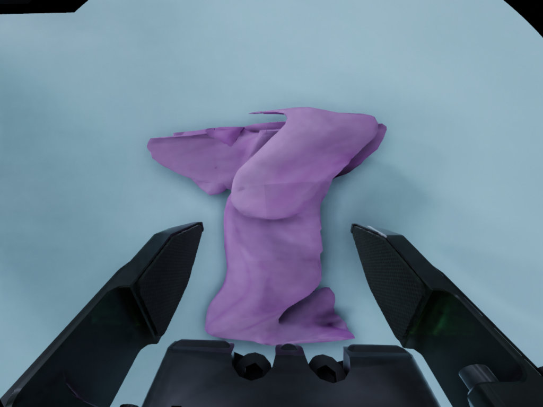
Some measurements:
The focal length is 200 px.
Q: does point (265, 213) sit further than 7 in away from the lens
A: no
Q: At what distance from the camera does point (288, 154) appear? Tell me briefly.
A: The image puts point (288, 154) at a depth of 4.2 in.
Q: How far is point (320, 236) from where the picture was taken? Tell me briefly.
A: The camera sees point (320, 236) at a depth of 4.5 in.
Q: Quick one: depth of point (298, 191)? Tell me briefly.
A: The distance from the camera to point (298, 191) is 4.3 in.
